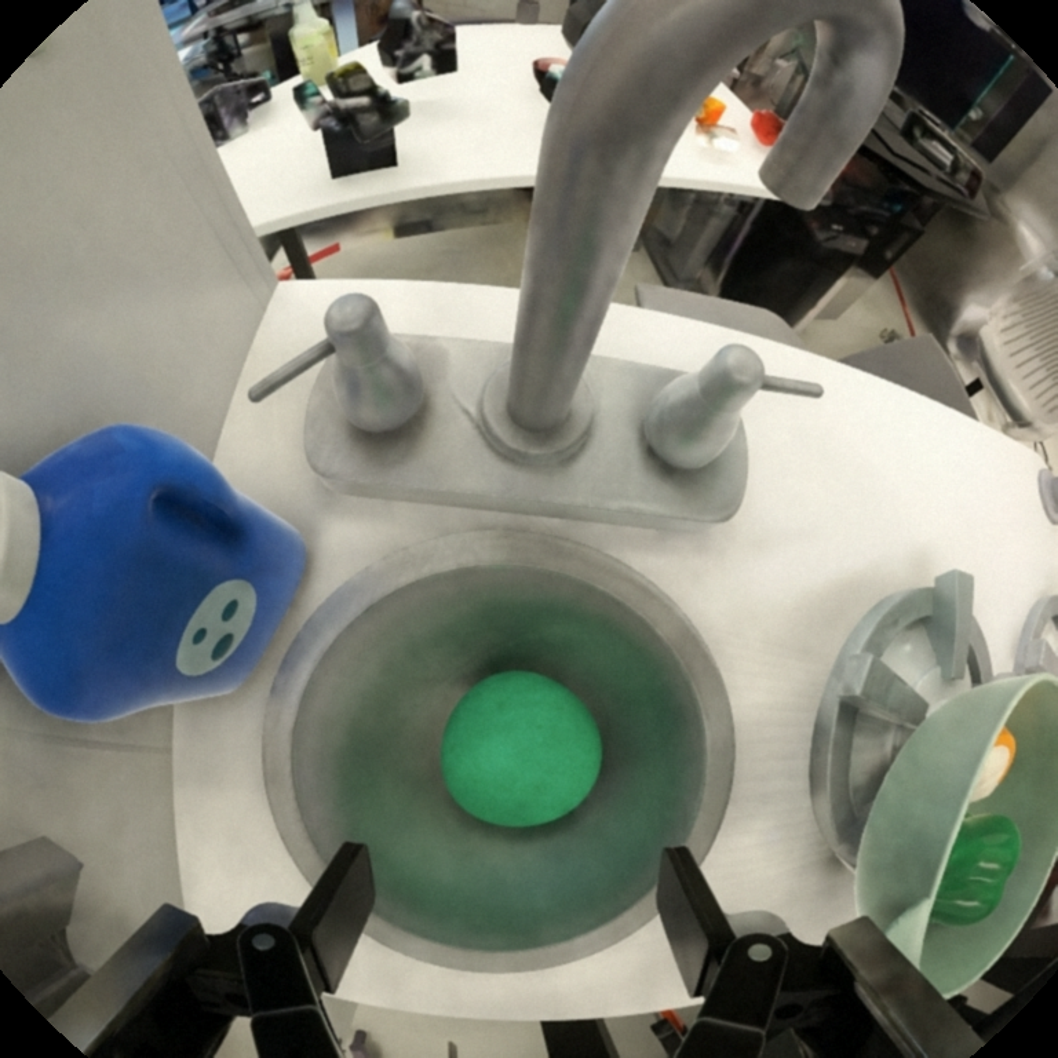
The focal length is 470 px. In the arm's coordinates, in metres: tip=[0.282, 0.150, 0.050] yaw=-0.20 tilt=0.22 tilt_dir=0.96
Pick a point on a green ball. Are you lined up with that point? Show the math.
Green ball: at (550, 751)
Spot straight below the gripper: (508, 812)
Error right in the picture ≈ 0.015 m
Error up in the picture ≈ 0.023 m
Picture right, in the arm's axes = (cos(yaw), sin(yaw)) = (cos(-0.20), sin(-0.20)) = (0.980, -0.199)
Picture up, in the arm's axes = (-sin(yaw), cos(yaw)) = (0.199, 0.980)
Move = error right × picture right + error up × picture up = 0.015 × (0.980, -0.199) + 0.023 × (0.199, 0.980) = (0.019, 0.020) m
New position = tip + move = (0.282, 0.150) + (0.019, 0.020) = (0.301, 0.170) m
Length of the move = √(0.019² + 0.020²) = 0.028 m
Lined up (within 0.02 m)? 0.028 ≥ 0.02, so no
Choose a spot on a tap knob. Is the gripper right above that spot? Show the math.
Tap knob: at (682, 433)
Spot straight below the gripper: (508, 812)
Error right in the picture ≈ 0.047 m
Error up in the picture ≈ 0.121 m
Picture right, in the arm's axes = (cos(yaw), sin(yaw)) = (cos(-0.20), sin(-0.20)) = (0.980, -0.199)
Picture up, in the arm's axes = (-sin(yaw), cos(yaw)) = (0.199, 0.980)
Move = error right × picture right + error up × picture up = 0.047 × (0.980, -0.199) + 0.121 × (0.199, 0.980) = (0.070, 0.109) m
New position = tip + move = (0.282, 0.150) + (0.070, 0.109) = (0.352, 0.259) m
Length of the move = √(0.070² + 0.109²) = 0.130 m
Lined up (within 0.02 m)? 0.130 ≥ 0.02, so no
